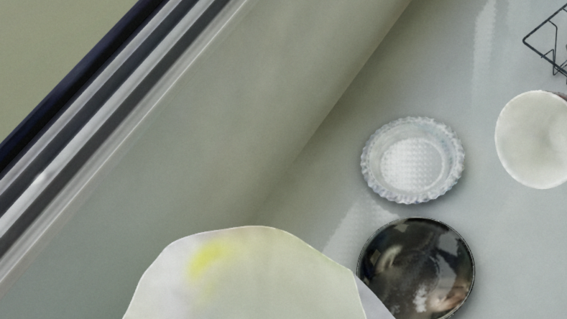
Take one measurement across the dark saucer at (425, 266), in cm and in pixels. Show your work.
Actual size ≈ 15.7 cm
Endpoints: (381, 226), (458, 310)
Size in the image = √((458 − 381)² + (310 − 226)²) = 114 px
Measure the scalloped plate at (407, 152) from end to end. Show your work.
Actual size ≈ 15.1 cm
Endpoints: (361, 160), (464, 160)
Size in the image = 464 − 361 = 103 px
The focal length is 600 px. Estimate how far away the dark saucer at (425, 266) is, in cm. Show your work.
Depth = focal length × actual size / size in the image = 600 × 15.7 / 114 = 82.6 cm
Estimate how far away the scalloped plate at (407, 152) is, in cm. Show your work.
Depth = focal length × actual size / size in the image = 600 × 15.1 / 103 = 88.0 cm
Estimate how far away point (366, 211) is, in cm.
87.5
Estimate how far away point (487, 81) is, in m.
0.96
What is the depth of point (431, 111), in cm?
94.5
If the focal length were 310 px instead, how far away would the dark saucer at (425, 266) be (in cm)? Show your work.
Depth = focal length × actual size / size in the image = 310 × 15.7 / 114 = 42.7 cm
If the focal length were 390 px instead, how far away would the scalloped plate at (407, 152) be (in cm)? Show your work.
Depth = focal length × actual size / size in the image = 390 × 15.1 / 103 = 57.2 cm
